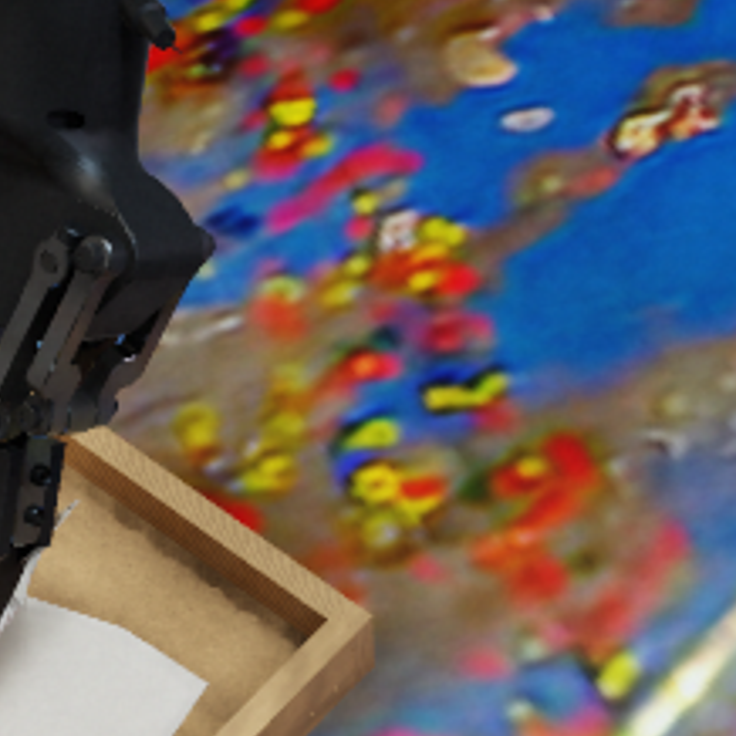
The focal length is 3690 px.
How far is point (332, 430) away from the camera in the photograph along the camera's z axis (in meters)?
1.011

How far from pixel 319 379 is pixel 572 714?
12.6 cm

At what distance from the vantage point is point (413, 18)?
1095 mm

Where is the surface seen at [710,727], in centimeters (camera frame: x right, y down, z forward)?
(8.9, 9.3, 95.5)

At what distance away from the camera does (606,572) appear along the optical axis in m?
0.982

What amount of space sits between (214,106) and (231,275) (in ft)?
0.202

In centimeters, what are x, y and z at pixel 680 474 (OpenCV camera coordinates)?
(8.4, 2.9, 100.0)

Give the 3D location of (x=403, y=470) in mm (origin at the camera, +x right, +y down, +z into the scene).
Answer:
(10, 28, 1003)

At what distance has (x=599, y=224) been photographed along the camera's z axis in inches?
41.30

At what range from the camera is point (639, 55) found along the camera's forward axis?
42.68 inches

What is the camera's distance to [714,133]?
1067 mm

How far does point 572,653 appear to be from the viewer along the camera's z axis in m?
0.968

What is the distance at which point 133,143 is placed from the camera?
0.845 m

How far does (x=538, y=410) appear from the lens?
101.3 cm

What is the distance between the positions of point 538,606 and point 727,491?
0.063 m

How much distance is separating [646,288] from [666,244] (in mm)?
16
